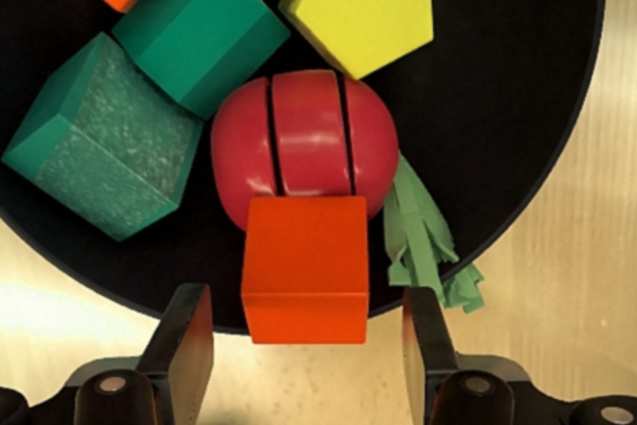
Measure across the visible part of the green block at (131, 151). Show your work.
Actual span ≈ 4.9 cm
Edges: (41, 89), (184, 188)
Apparent span = sqrt((184 - 41)^2 + (188 - 89)^2) = 174 px
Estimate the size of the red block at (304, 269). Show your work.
Actual span ≈ 4.1 cm
Edges: (304, 196), (304, 343)
Apparent span = 343 - 196 = 147 px
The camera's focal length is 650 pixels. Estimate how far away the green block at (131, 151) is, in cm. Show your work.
Distance from the camera = focal length * actual span / apparent span = 650 * 4.9 / 174 = 18.3 cm
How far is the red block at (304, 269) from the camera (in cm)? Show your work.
Distance from the camera = focal length * actual span / apparent span = 650 * 4.1 / 147 = 18.1 cm
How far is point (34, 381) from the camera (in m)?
0.26
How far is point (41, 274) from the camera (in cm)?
24.5
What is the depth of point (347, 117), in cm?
18.5
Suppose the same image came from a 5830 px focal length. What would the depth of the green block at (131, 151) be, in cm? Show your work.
Distance from the camera = focal length * actual span / apparent span = 5830 * 4.9 / 174 = 164.2 cm
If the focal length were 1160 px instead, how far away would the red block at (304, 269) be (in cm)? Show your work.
Distance from the camera = focal length * actual span / apparent span = 1160 * 4.1 / 147 = 32.4 cm
